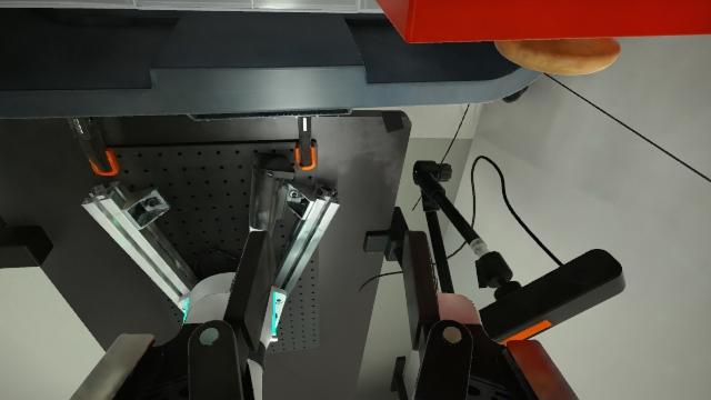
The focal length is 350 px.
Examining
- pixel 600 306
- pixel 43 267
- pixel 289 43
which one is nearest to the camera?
pixel 289 43

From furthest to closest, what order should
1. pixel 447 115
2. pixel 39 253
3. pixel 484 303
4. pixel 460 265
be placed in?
1. pixel 460 265
2. pixel 484 303
3. pixel 447 115
4. pixel 39 253

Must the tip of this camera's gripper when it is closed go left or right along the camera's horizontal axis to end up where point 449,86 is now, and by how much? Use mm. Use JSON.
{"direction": "right", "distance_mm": 71}

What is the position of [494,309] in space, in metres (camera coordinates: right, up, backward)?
(0.124, -0.097, -0.309)

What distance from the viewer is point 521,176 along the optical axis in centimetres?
115.8

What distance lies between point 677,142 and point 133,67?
34.98 inches

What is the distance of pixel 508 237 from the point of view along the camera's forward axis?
49.76 inches

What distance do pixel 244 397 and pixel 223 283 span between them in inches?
20.41

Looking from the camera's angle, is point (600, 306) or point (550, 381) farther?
point (600, 306)

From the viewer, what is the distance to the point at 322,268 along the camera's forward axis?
0.705m

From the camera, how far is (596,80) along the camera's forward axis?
0.842 m

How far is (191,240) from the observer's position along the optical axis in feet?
1.922

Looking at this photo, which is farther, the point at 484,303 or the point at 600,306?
the point at 484,303

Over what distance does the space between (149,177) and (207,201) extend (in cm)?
8.5

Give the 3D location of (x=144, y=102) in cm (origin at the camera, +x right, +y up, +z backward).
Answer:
(-12.9, 5.9, -21.2)

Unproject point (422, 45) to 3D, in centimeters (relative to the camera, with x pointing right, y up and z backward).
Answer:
(5.5, 12.6, -28.3)

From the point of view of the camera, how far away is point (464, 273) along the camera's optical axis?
1643 mm

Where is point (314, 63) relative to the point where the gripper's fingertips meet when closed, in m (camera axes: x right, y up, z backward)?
(-0.019, 0.102, -0.078)

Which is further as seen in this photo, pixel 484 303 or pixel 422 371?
pixel 484 303

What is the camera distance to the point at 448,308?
107 mm

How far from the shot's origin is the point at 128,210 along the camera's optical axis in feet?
1.578

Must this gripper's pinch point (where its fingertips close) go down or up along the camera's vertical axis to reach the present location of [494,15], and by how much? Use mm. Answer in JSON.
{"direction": "up", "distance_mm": 42}

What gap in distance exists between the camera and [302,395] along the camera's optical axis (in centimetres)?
109.1

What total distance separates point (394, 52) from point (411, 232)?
18.9cm

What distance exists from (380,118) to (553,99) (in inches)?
28.74

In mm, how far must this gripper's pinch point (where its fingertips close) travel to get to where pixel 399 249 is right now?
514

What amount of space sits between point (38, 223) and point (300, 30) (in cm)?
53.8
